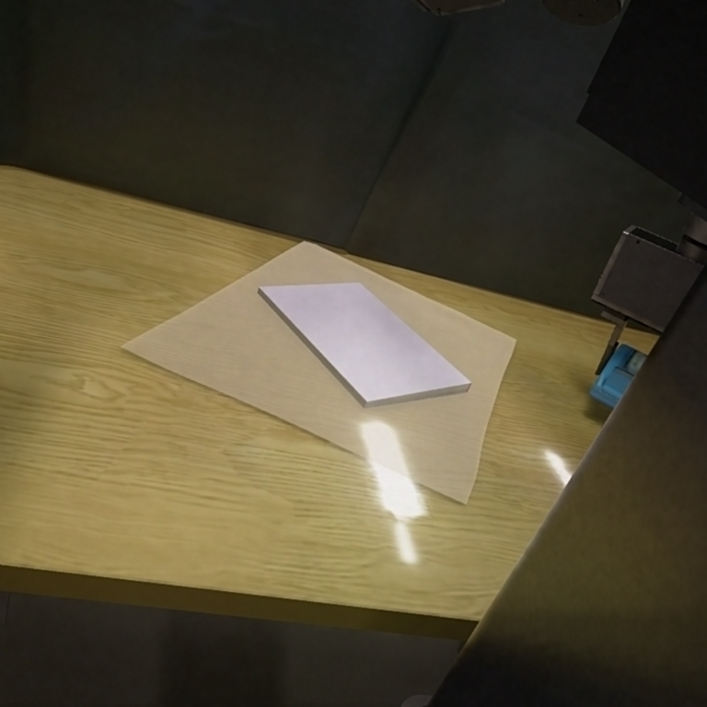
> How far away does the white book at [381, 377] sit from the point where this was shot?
Measured from the camera, the white book at [381, 377] is 71.2 cm away.
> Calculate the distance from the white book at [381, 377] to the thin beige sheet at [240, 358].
Straight-line distance, the white book at [381, 377] to the thin beige sheet at [240, 358]: 14.0 cm.
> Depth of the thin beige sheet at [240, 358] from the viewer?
The thin beige sheet at [240, 358] appears at a camera distance of 67.8 cm.
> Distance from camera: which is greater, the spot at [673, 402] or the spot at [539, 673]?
Of the spot at [673, 402] and the spot at [539, 673], the camera is farther from the spot at [539, 673].
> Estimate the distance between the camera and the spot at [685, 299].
The spot at [685, 299] is at a depth of 27.6 cm.
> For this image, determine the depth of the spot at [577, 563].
The camera sees the spot at [577, 563] at a depth of 30.2 cm.
